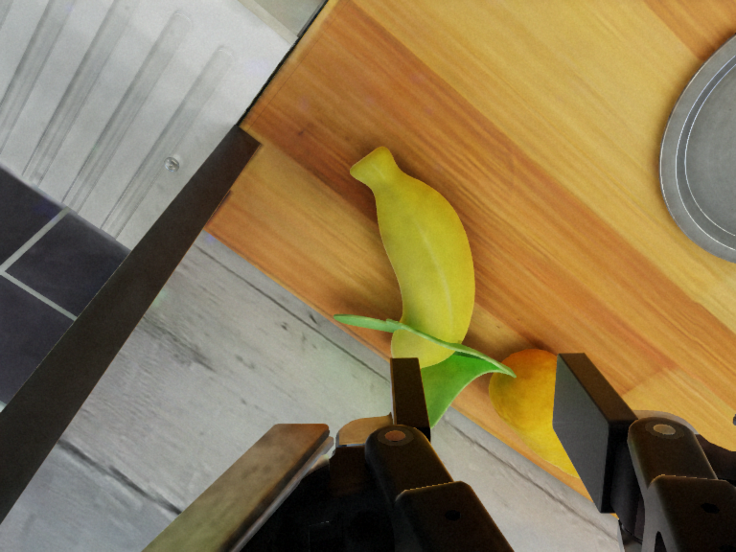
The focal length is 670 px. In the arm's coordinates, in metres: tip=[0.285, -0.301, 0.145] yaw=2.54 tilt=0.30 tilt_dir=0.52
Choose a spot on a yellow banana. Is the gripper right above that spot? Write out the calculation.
Yellow banana: at (412, 207)
Spot straight below the gripper: (477, 209)
Gap right in the image ≈ -0.023 m
Gap up in the image ≈ 0.013 m
Image right, in the arm's axes = (cos(yaw), sin(yaw)) = (cos(2.54), sin(2.54)) = (-0.824, 0.566)
Image up, in the arm's axes = (-sin(yaw), cos(yaw)) = (-0.566, -0.824)
Move = gap right × image right + gap up × image up = -0.023 × (-0.824, 0.566) + 0.013 × (-0.566, -0.824) = (0.012, -0.024) m
New position = tip + move = (0.285, -0.301) + (0.012, -0.024) = (0.297, -0.325) m
Distance to move = √(0.012² + (-0.024)²) = 0.027 m
Lined up (within 0.02 m)? 0.027 ≥ 0.02, so no
